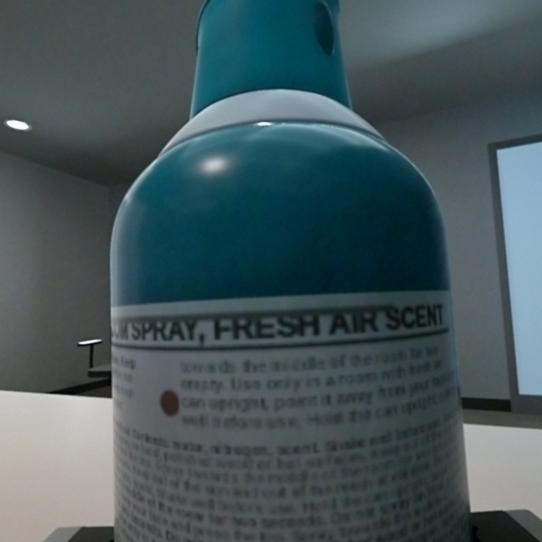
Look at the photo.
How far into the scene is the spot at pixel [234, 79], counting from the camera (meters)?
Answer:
~0.066m
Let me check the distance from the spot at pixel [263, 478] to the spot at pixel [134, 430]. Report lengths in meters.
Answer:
~0.021m
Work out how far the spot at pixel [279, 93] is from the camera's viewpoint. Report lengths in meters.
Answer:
~0.062m
